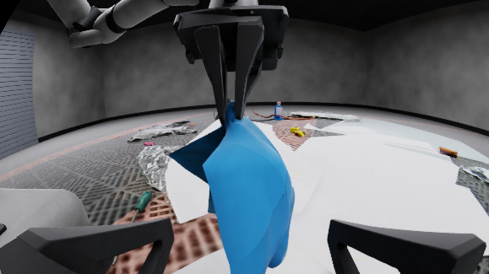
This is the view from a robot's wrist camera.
How far from the camera would you say the blue cloth scrap at (243,163) is?
Answer: The blue cloth scrap at (243,163) lies at roughly 107 millimetres from the camera.
On the wrist camera, does the arm need to shift up or down to be pointed dead at the blue cloth scrap at (243,163)?
Answer: In the camera picture, the jaws need to travel toward the blue cloth scrap at (243,163) by going up.
In this wrist-cam shot, should you move up or down to point straight at the spot at (268,203)?
Answer: Judging by the wrist camera, the tool tip reaches alignment with the spot at (268,203) by moving up.
Does the spot at (341,210) lie on the left-hand or right-hand side of the gripper?
Answer: Relative to the end effector, the spot at (341,210) falls on the right.
Measured only along the gripper's pointing direction, how far away from the fingertips is the spot at (341,210)?
Answer: Along the gripper's pointing direction, the spot at (341,210) lies ahead of the fingertips by 328 millimetres.
How far is the spot at (268,203) in front of your fingers, counting only the direction they point?
Answer: The forward offset of the spot at (268,203) from the gripper's fingertips along the gripper's axis is 10 millimetres.
